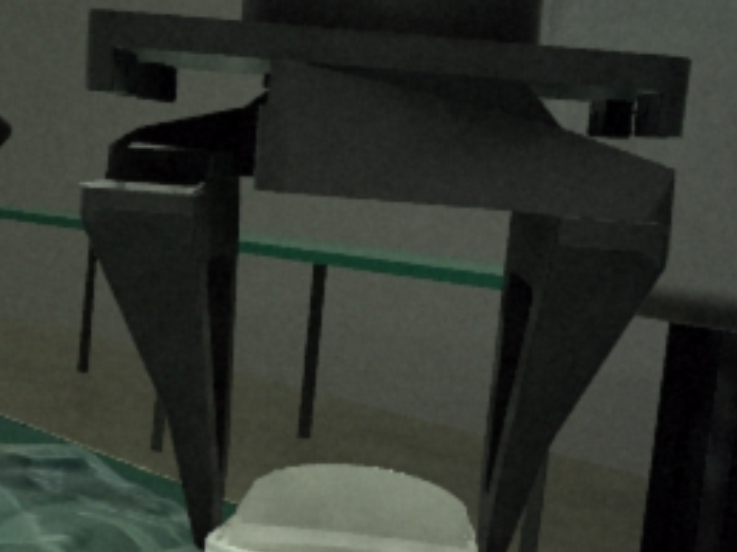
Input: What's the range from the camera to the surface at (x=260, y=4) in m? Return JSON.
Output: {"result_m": 0.21}
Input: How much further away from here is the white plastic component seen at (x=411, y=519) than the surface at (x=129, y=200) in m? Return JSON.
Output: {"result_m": 0.08}
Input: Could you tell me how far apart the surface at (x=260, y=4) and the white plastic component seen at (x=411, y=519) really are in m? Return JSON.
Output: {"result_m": 0.13}
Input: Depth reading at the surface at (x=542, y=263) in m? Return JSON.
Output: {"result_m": 0.21}
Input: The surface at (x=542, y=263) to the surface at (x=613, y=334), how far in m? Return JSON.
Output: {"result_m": 0.02}
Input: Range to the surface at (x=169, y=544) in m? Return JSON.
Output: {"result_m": 0.33}
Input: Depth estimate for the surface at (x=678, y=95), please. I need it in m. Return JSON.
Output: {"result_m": 0.20}
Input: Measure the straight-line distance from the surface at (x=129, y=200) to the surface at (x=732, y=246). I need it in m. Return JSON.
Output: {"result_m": 0.44}
